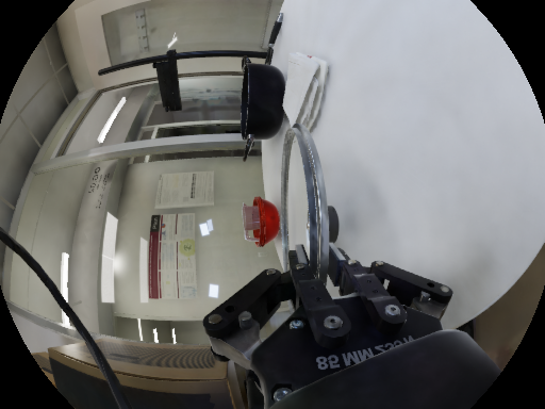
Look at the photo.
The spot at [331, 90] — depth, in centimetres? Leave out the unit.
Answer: 25.9
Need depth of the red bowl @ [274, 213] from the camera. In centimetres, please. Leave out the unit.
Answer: 58.1
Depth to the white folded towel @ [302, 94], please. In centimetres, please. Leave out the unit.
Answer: 30.0
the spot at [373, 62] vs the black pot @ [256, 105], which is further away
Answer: black pot @ [256, 105]
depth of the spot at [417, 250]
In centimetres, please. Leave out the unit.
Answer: 13.9
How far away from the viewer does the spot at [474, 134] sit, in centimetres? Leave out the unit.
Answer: 7.8
